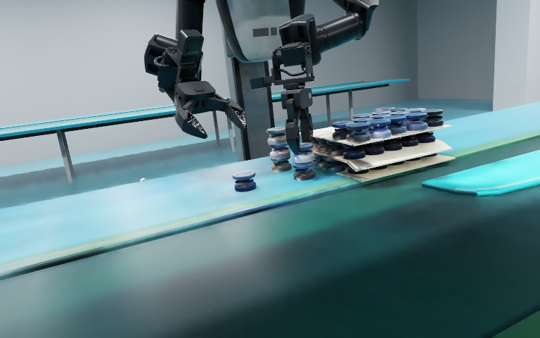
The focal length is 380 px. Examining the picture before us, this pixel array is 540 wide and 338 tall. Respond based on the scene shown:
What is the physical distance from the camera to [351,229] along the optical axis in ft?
2.34

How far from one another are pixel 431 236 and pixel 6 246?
2.737 feet

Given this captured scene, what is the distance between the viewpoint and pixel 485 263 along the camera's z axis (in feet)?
1.81

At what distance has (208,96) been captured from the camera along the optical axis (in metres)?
0.84

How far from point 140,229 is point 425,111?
81.7 cm

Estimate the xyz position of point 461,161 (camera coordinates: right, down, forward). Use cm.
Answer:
(54.8, -2.1, 108.3)

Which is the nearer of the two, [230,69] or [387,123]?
[387,123]

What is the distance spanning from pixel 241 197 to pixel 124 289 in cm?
39.9

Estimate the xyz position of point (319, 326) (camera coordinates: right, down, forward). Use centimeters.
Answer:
(6.0, 18.9, 45.5)

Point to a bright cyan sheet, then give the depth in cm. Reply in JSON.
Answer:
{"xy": [465, 180], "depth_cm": 86.6}

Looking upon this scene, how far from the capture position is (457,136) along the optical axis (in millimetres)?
1353

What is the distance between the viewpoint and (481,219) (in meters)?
0.70

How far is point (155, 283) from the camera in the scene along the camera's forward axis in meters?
0.59

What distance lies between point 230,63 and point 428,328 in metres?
1.21

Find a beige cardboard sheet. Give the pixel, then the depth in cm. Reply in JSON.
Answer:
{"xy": [394, 170], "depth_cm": 100.8}

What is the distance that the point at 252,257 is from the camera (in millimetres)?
646

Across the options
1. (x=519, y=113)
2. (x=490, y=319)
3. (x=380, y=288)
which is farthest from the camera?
(x=519, y=113)

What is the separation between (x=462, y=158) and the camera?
111.6cm

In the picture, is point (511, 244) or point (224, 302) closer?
point (224, 302)
